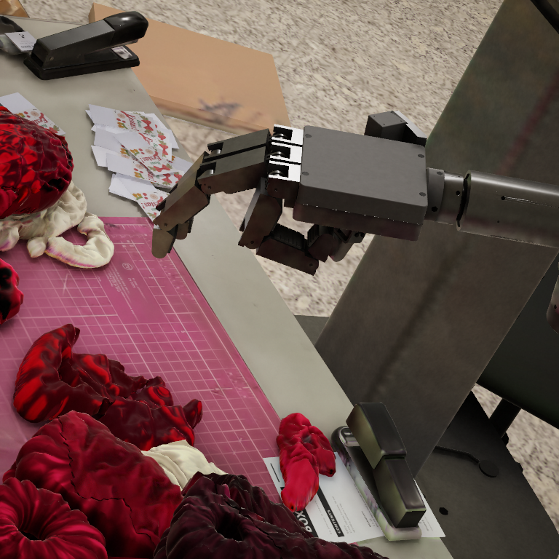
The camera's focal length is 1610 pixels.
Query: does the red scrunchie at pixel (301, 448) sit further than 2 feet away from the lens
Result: yes
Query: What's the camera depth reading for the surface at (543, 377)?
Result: 7.0 feet
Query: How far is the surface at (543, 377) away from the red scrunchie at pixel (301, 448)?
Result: 2.6 feet
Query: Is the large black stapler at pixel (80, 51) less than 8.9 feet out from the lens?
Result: yes
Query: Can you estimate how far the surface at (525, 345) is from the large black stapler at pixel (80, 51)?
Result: 2.5 feet
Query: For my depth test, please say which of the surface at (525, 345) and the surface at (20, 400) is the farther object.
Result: the surface at (525, 345)
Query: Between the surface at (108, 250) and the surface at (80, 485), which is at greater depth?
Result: the surface at (108, 250)
